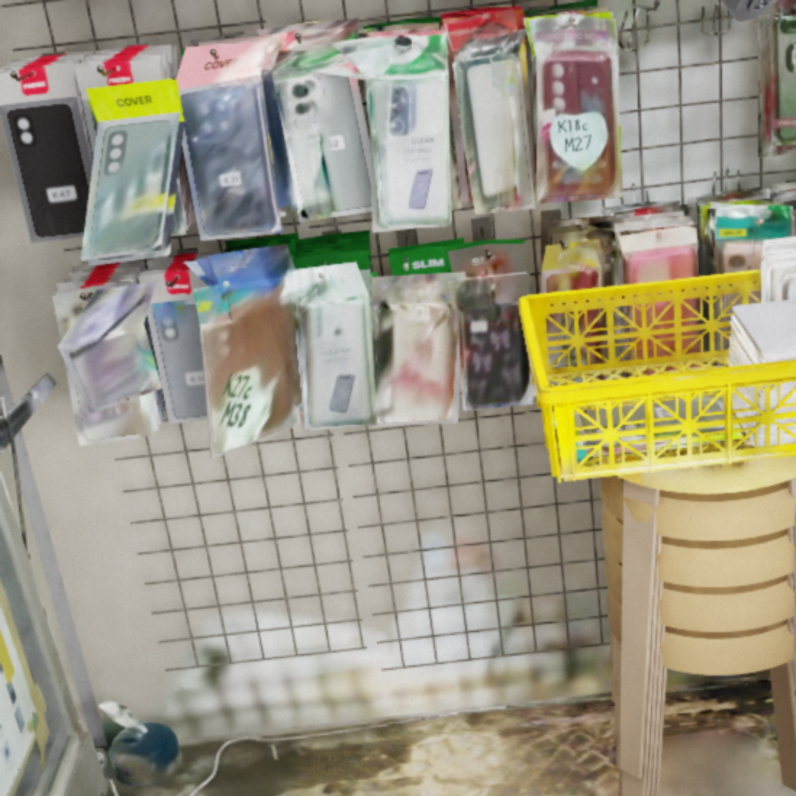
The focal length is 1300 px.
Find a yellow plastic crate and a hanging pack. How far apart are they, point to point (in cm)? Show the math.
Yellow plastic crate: pixel (625, 390), depth ≈ 136.5 cm
Hanging pack: pixel (587, 113), depth ≈ 157.1 cm
Gap across the image ≈ 34.7 cm
Depth gap = 157.1 - 136.5 = 20.6 cm
Straight-line distance = sqrt(gap across the image^2 + depth gap^2) = sqrt(34.7^2 + 20.6^2) = 40.4 cm
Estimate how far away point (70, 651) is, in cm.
215.0
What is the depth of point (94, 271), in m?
1.801
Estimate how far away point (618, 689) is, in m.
1.870
